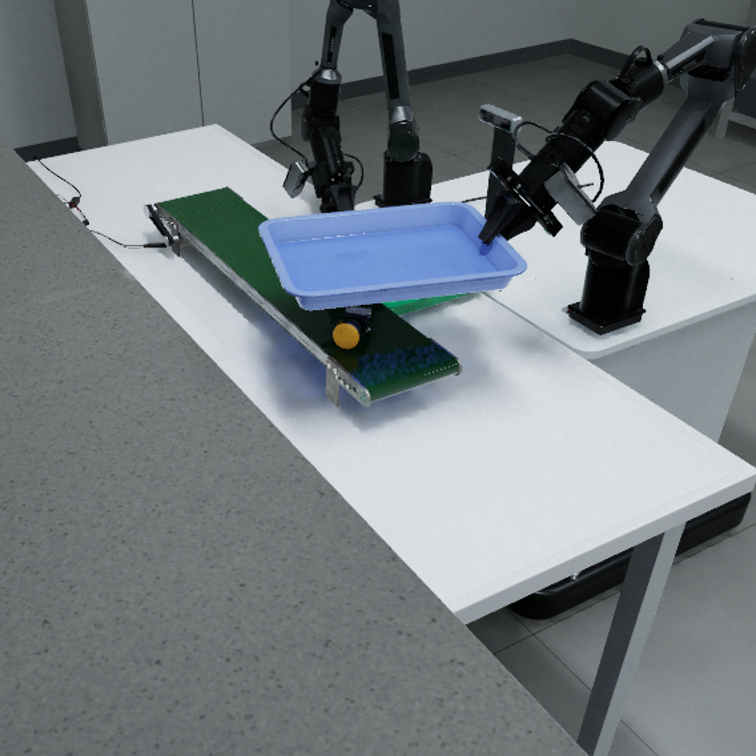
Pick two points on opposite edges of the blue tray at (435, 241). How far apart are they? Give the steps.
True size ≈ 32.0 cm
Edges: (273, 266), (508, 242)
Size in pixels = √((508 - 273)² + (266 - 242)²) = 236 px
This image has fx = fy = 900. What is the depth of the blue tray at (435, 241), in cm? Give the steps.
Distance from the camera = focal length × true size / size in pixels = 900 × 32.0 / 236 = 122.0 cm
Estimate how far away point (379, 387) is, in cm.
119.1
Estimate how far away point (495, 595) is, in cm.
99.1
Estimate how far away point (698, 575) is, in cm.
203.2
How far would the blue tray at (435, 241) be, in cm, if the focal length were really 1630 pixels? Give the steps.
Distance from the camera = focal length × true size / size in pixels = 1630 × 32.0 / 236 = 221.0 cm
